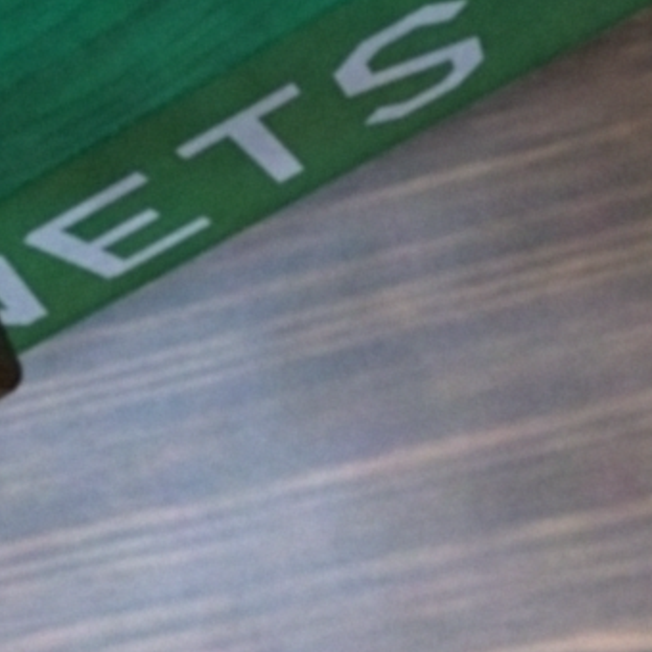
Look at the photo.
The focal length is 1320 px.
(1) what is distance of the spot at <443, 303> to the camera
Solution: The spot at <443, 303> sits about 7.1 in away.
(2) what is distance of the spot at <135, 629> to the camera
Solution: The spot at <135, 629> sits about 7.3 in away.
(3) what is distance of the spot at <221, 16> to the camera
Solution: The spot at <221, 16> sits about 4.8 in away.
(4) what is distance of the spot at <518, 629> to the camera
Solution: The spot at <518, 629> sits about 6.9 in away.
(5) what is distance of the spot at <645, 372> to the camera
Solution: The spot at <645, 372> sits about 6.9 in away.
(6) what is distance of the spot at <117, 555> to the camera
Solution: The spot at <117, 555> sits about 7.3 in away.
